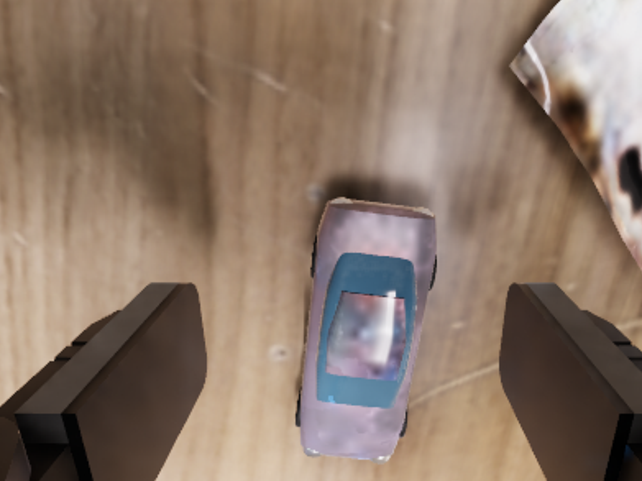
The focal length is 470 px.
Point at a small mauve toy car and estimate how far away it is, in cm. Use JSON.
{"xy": [363, 340], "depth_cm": 10.4}
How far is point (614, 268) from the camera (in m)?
0.121
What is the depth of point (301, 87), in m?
0.106
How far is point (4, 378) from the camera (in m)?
0.130
